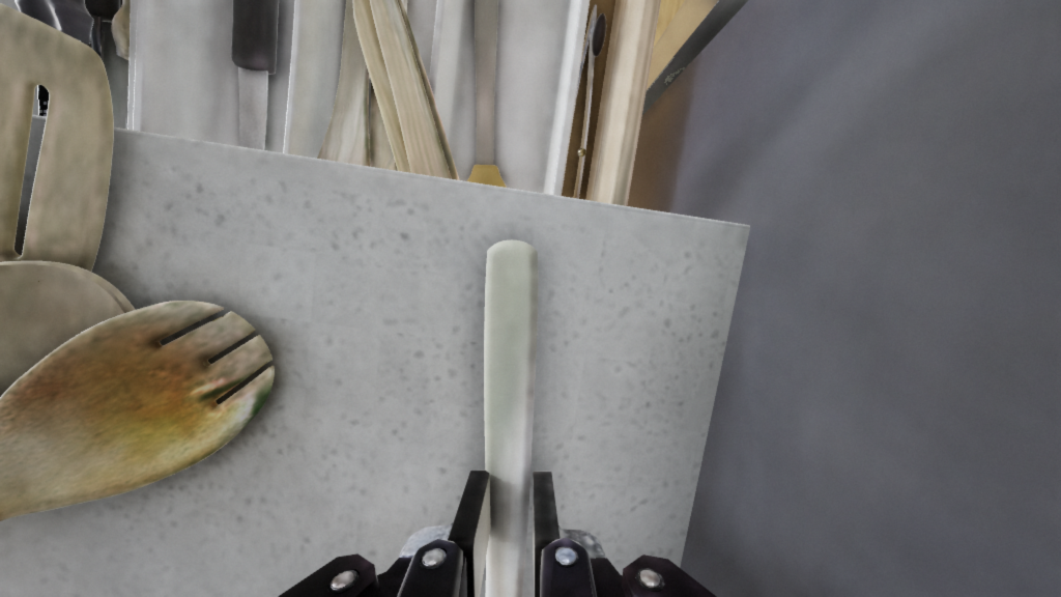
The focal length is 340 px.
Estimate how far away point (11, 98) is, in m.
0.109
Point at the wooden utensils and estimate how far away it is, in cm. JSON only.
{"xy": [386, 106], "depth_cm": 22.9}
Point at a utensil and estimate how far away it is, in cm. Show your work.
Pixel: (510, 527)
Edges: (484, 418), (533, 419)
Size in the image = sqrt((533 - 484)^2 + (419 - 418)^2) = 49 px
Real size ≈ 1.7 cm
Distance = focal length * real size / size in the image = 340 * 1.7 / 49 = 11.8 cm
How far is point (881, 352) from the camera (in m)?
0.087
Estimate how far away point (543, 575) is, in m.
0.075
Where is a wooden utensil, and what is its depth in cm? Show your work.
Pixel: (133, 419)
Edges: (91, 326), (153, 482)
Size in the image = sqrt((153 - 91)^2 + (482 - 326)^2) = 168 px
Real size ≈ 6.1 cm
Distance = focal length * real size / size in the image = 340 * 6.1 / 168 = 12.3 cm
